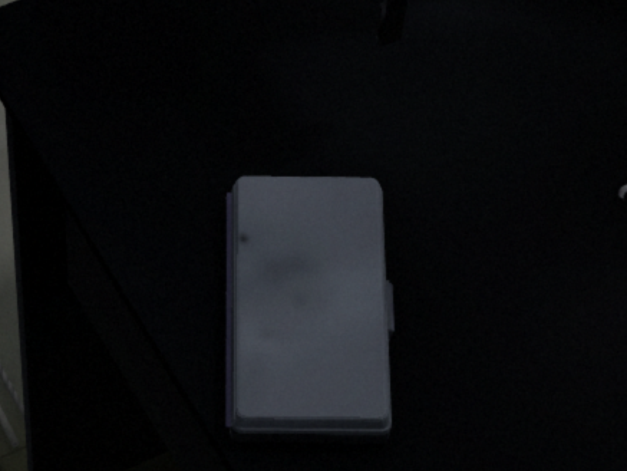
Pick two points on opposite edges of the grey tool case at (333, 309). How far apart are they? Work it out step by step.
Actual size ≈ 13.5 cm
Opposite edges: (226, 309), (393, 310)
Size in pixels = √((393 − 226)² + (310 − 309)²) = 167 px
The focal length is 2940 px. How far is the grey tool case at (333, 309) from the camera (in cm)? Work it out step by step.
Distance from the camera = focal length × actual size / size in pixels = 2940 × 13.5 / 167 = 237.7 cm
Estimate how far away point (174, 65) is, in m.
2.575
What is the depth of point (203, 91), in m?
2.556
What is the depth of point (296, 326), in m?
2.348
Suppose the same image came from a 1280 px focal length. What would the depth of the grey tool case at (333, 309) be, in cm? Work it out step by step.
Distance from the camera = focal length × actual size / size in pixels = 1280 × 13.5 / 167 = 103.5 cm
